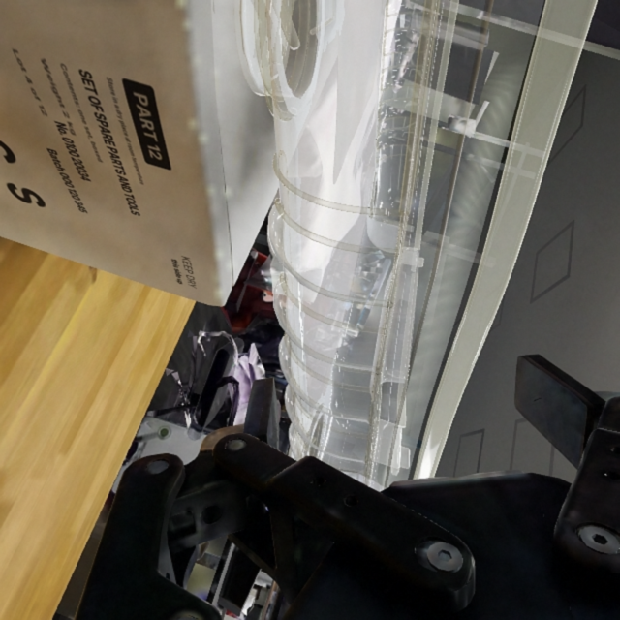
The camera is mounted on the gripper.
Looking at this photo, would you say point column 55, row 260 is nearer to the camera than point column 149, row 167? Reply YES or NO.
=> NO.
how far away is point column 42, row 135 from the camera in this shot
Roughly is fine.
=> 13 centimetres.
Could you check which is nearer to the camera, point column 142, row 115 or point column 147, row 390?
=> Point column 142, row 115.
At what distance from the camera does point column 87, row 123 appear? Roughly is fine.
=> 12 centimetres.
